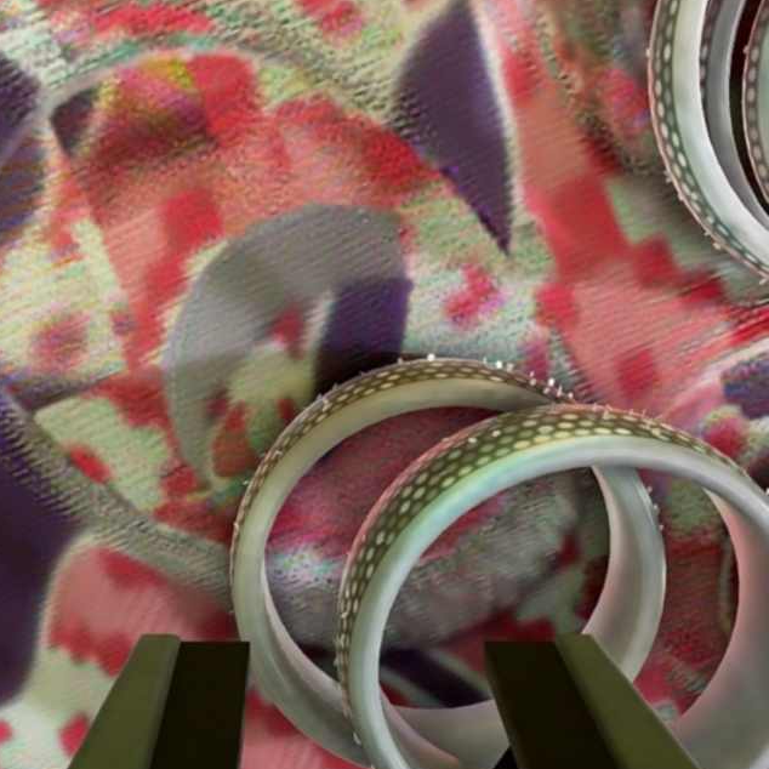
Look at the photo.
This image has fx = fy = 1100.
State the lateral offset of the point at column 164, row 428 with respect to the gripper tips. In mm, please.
29 millimetres to the left.
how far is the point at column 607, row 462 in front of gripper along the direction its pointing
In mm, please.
27 millimetres.
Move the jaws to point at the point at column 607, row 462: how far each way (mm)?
32 millimetres to the right / 23 millimetres up.
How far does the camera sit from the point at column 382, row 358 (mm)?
174 millimetres.
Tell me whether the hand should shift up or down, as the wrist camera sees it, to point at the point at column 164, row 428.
Up.
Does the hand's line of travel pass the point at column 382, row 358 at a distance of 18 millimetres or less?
No.
